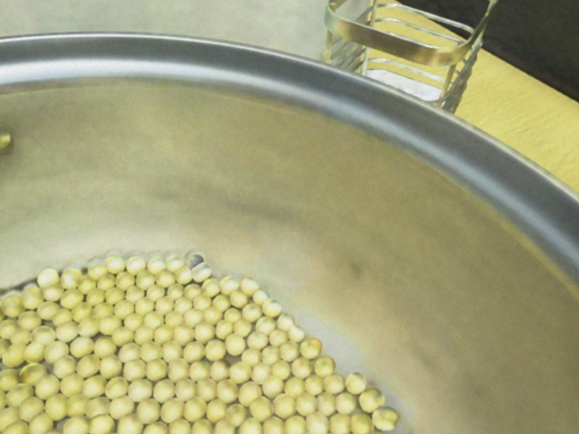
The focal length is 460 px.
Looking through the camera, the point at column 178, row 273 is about eighteen centimetres away.
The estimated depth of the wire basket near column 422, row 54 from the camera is twenty-two centimetres.
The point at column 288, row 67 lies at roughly fifteen centimetres from the camera.
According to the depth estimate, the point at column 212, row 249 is eighteen centimetres from the camera.
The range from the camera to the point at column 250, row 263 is eighteen centimetres.
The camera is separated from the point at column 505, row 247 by twelve centimetres.
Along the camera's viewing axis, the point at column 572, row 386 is eleven centimetres out.
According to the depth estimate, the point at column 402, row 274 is sixteen centimetres from the camera.
